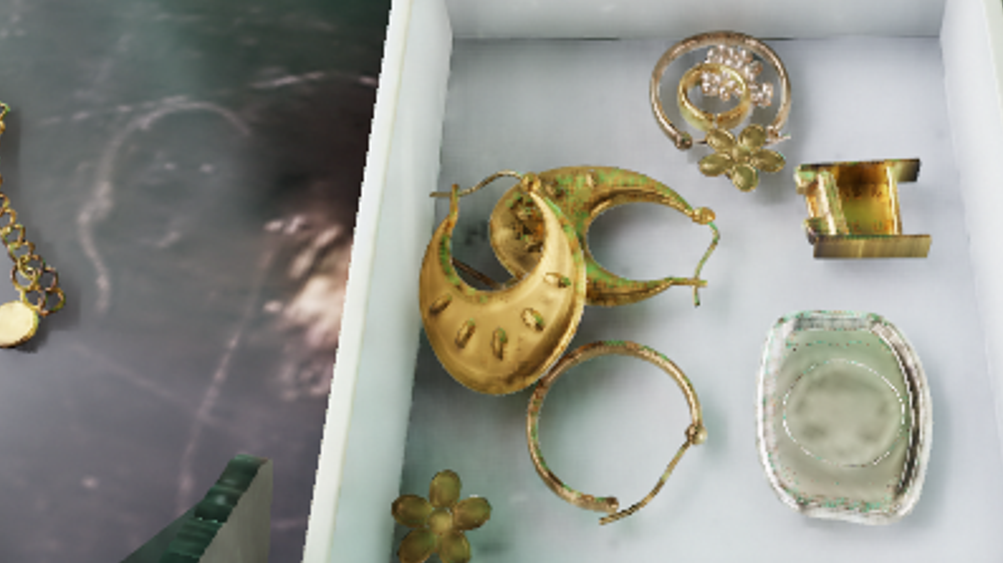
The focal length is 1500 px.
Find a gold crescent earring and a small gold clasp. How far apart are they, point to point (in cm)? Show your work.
Gold crescent earring: at (549, 311), depth ≈ 15.2 cm
Small gold clasp: at (870, 223), depth ≈ 16.6 cm
Difference across the image ≈ 3.5 cm
Depth difference = 16.6 − 15.2 = 1.4 cm
Total distance = √(difference across the image² + depth difference²) = √(3.5² + 1.4²) = 3.8 cm
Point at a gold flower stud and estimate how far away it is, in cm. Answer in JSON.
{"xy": [453, 521], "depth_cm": 14.3}
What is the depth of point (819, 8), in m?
0.180
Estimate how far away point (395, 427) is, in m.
0.147
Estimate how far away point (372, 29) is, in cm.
18.8
